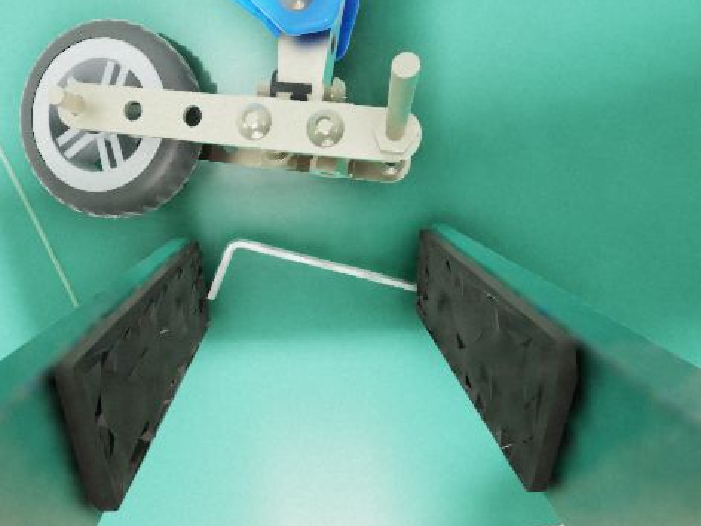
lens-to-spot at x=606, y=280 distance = 0.102 m.
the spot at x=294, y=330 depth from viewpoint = 0.096 m.
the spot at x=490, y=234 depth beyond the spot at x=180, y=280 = 0.023 m.
